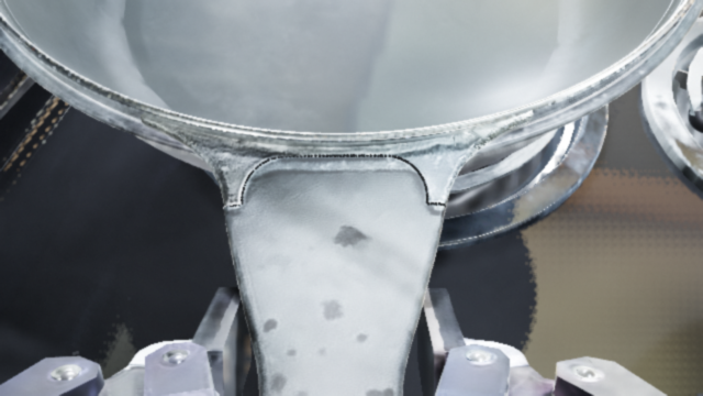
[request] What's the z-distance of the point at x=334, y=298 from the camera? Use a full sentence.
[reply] Along the camera's viewing axis, the point at x=334, y=298 is 152 mm out.
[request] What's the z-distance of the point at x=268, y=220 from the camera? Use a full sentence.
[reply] Along the camera's viewing axis, the point at x=268, y=220 is 167 mm out.
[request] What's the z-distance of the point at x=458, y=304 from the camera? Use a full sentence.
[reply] Along the camera's viewing axis, the point at x=458, y=304 is 287 mm out.
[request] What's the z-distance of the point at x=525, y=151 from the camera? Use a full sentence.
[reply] Along the camera's viewing axis, the point at x=525, y=151 is 329 mm out.
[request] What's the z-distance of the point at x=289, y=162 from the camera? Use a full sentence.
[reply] Along the camera's viewing axis, the point at x=289, y=162 is 174 mm out.
